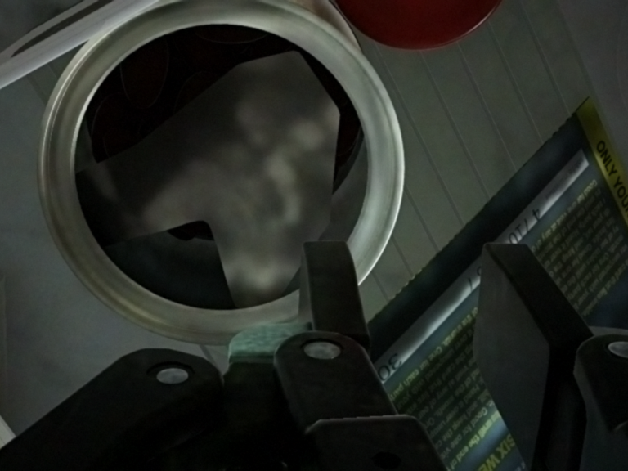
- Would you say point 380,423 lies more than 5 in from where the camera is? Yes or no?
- no
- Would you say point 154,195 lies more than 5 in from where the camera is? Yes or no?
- yes
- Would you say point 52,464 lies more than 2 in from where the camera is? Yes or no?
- yes
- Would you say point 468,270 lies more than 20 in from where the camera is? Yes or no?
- no
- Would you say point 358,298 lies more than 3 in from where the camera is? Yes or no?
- yes
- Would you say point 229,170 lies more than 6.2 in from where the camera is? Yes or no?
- yes
